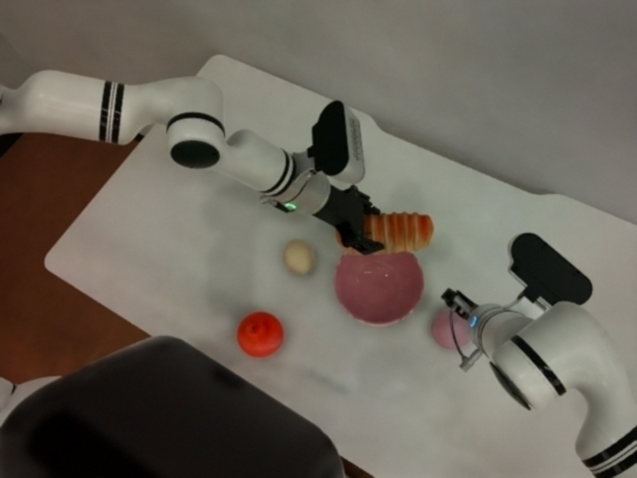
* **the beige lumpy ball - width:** 0.06 metres
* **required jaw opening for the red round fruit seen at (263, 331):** 0.08 metres
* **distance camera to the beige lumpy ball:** 0.91 metres
